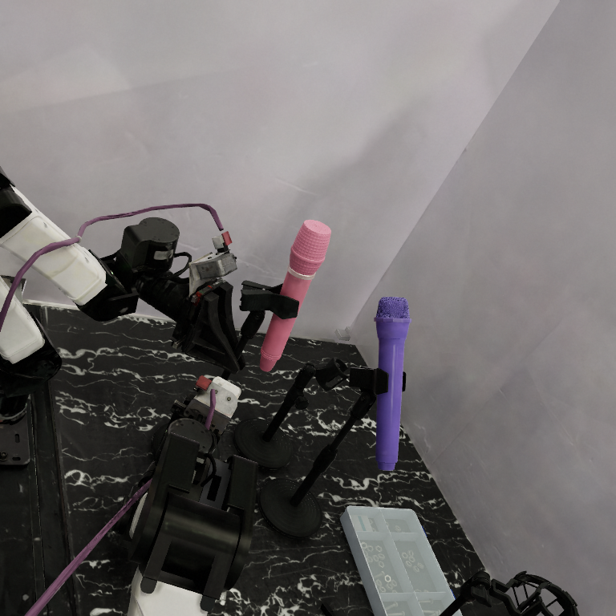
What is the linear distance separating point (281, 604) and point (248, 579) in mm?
58

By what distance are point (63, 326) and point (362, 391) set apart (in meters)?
0.559

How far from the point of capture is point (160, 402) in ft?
3.688

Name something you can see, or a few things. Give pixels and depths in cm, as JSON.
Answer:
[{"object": "pink microphone", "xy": [314, 245], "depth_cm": 83.0}, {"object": "plastic compartment box", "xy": [409, 557], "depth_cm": 106.8}, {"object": "purple microphone", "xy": [397, 323], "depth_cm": 88.7}]

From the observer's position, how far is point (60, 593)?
80.7cm

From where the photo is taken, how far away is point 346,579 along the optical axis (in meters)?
1.011

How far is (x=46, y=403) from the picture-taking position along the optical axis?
40.42 inches

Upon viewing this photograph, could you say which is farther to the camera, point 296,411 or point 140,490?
point 296,411

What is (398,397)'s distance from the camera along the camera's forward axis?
89.6cm

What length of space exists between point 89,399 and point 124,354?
136 millimetres

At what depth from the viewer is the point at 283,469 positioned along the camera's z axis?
3.719 feet

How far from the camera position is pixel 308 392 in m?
1.337

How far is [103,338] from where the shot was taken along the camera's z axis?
1.184 metres

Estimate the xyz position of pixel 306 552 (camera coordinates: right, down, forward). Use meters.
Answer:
(-0.002, 0.375, 1.017)

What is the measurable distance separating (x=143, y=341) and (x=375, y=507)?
0.513 m

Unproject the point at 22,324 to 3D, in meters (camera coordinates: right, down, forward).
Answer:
(-0.363, 0.021, 0.843)

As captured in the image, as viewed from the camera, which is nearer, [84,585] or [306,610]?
[84,585]

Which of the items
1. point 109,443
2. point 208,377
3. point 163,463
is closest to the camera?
point 163,463
